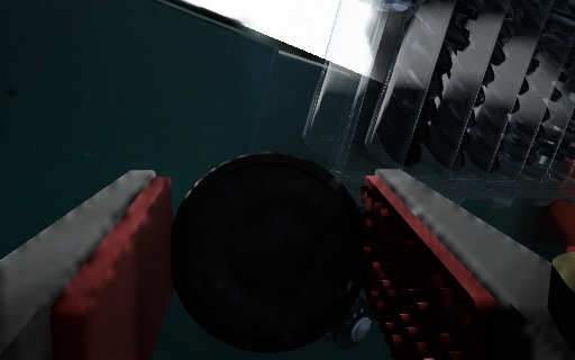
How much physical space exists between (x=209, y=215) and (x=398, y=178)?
34mm

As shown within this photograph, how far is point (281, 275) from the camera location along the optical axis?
107 mm

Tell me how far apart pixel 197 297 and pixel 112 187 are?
2.6cm

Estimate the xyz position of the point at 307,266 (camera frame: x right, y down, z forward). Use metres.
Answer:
(0.004, 0.016, 0.108)

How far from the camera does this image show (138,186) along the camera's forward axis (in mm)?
94

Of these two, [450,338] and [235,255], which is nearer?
[450,338]

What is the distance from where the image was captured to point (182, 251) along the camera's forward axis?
0.350 ft

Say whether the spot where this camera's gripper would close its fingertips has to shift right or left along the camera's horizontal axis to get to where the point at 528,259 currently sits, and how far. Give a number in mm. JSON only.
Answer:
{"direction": "right", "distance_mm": 29}

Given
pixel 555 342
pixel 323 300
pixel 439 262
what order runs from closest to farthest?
pixel 555 342, pixel 439 262, pixel 323 300

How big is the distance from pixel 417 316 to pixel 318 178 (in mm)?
42

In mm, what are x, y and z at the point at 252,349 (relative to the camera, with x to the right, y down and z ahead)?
(-6, 30, 105)

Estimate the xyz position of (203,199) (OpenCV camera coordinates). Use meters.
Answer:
(-0.015, 0.004, 0.107)

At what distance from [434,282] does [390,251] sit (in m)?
0.024

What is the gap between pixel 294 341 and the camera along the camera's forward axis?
10.6 cm

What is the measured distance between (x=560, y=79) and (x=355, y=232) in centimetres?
36.0

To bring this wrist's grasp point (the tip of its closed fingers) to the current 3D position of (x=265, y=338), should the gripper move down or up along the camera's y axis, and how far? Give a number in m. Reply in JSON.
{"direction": "down", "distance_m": 0.019}

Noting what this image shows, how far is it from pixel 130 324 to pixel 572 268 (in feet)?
0.162

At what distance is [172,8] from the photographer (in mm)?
234

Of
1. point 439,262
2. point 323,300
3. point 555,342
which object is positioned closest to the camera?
point 555,342

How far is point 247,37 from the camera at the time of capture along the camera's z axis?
264 millimetres

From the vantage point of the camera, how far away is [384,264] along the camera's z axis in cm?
8.8

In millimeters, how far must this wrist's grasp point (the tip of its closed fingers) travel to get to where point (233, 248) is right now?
7

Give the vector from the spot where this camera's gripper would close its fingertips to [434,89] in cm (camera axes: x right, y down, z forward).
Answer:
(8.4, -6.0, 21.6)

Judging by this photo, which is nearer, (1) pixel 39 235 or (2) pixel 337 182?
(1) pixel 39 235

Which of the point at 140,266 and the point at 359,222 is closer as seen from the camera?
the point at 140,266

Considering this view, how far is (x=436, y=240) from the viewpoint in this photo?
0.071 meters

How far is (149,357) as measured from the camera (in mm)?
84
